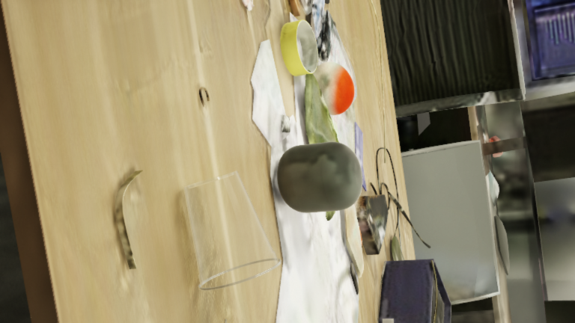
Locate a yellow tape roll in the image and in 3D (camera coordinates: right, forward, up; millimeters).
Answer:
[310,44], at (36, 1038, 186)

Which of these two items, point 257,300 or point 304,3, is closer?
point 257,300

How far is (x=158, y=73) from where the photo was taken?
2.180 ft

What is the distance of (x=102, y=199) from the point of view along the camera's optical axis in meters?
0.563

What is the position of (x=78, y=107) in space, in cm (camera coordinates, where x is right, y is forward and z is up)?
(-17.5, 54.8, 4.5)

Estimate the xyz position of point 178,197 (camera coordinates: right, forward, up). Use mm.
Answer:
(-112, 674, -37)

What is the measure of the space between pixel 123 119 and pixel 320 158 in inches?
12.73

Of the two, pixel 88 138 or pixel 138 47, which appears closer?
pixel 88 138

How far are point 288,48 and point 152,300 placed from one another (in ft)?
1.573

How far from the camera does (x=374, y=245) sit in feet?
4.066

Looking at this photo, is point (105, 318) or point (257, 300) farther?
point (257, 300)

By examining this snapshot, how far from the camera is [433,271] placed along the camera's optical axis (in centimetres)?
130.8

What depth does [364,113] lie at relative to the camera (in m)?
1.357

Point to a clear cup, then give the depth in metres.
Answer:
(241, 229), 0.651 metres

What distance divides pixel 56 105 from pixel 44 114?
17 mm

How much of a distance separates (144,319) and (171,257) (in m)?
0.073

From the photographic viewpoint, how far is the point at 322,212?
3.462 feet

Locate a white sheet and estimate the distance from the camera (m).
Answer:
[261,83], 0.890 m

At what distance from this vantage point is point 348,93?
3.394 ft

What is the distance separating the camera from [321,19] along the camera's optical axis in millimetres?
1113
